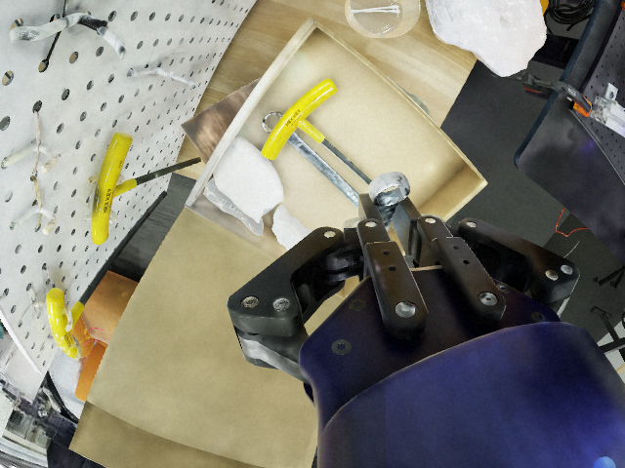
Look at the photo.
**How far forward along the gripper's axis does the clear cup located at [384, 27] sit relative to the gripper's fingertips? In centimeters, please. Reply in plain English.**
Roughly 28.4 cm.

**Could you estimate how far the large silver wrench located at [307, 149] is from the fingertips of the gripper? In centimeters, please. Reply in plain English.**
Distance is 16.8 cm.

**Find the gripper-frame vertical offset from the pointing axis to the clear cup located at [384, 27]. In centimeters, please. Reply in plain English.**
Around 16.0 cm up, I think.

